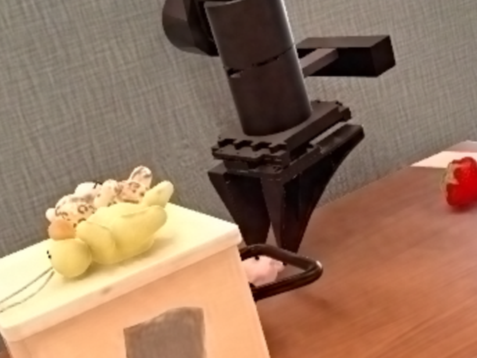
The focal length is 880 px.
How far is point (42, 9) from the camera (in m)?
0.709
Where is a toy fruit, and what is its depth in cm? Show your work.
Location: (469, 183)
Opposite edges: (454, 159), (473, 201)
Size in pixels = √((473 - 454)² + (201 - 159)²) = 46 px
True size ≈ 3.7 cm
Depth = focal length × true size / size in pixels = 880 × 3.7 / 46 = 70.8 cm
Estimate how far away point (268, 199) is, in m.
0.665
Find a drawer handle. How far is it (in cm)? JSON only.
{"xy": [311, 267], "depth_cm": 56.7}
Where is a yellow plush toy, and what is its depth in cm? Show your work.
Location: (106, 239)
Opposite edges: (64, 219), (85, 270)
Size in pixels = √((85 - 64)² + (270 - 219)²) = 55 px
True size ≈ 3.3 cm
Depth = focal length × true size / size in pixels = 880 × 3.3 / 55 = 52.8 cm
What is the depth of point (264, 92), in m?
0.651
